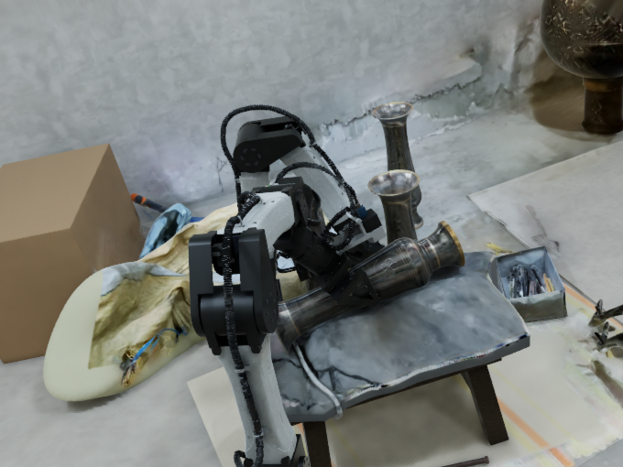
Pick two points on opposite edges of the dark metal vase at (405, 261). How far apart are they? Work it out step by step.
Actual span ~ 9.0 cm
Edges: (395, 239), (418, 287)
Span in pixels = sqrt((418 - 395)**2 + (287 - 239)**2) = 53 px
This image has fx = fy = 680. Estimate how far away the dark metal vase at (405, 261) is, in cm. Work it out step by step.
Depth = focal length * actual span / span in pixels = 680 * 9.0 / 53 = 115.5 cm
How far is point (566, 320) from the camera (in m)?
1.471
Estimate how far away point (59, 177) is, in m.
1.743
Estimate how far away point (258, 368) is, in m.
0.840
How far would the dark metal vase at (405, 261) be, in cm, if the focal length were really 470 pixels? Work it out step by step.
Depth = focal length * actual span / span in pixels = 470 * 9.0 / 53 = 79.8 cm
